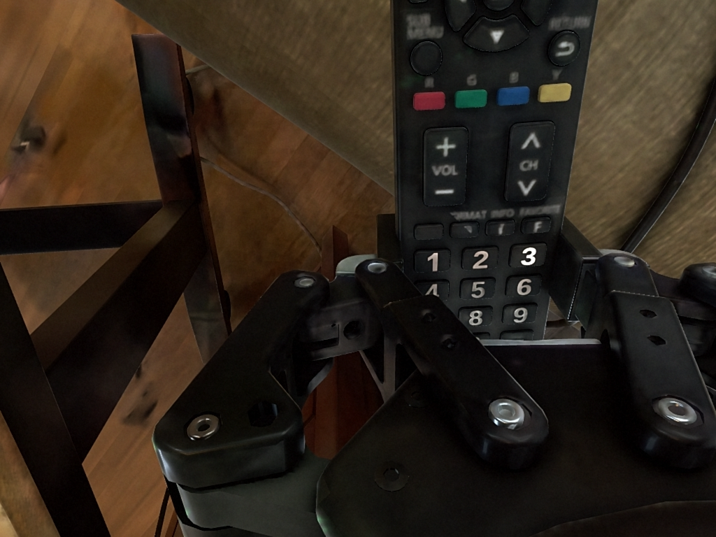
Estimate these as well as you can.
Estimate the camera's range to the black power cord near <673, 182>. Answer in cm. Answer in a sentence. Seen from the camera, the black power cord near <673, 182> lies at a depth of 22.0 centimeters.
Which is farther from the spot the photo was taken from, the point at <615, 238> or the point at <370, 21>? Answer in a sentence. Between the point at <370, 21> and the point at <615, 238>, the one that lies farther from the camera is the point at <615, 238>.
Please tell me the depth of the point at <448, 12> as seen from the camera. Answer in cm. Answer in a sentence. Seen from the camera, the point at <448, 12> lies at a depth of 11.0 centimeters.
What's the distance from my viewpoint to the point at <397, 426> (cm)? Answer in a sentence. The photo places the point at <397, 426> at a depth of 7.7 centimeters.
What distance separates the point at <334, 156> from the camera (cm)? Answer in a sentence. In this image, the depth of the point at <334, 156> is roughly 92.9 centimeters.
Say the depth of the point at <375, 176>. Answer in cm. Answer in a sentence. As far as I can tell, the point at <375, 176> is 28.8 centimeters from the camera.
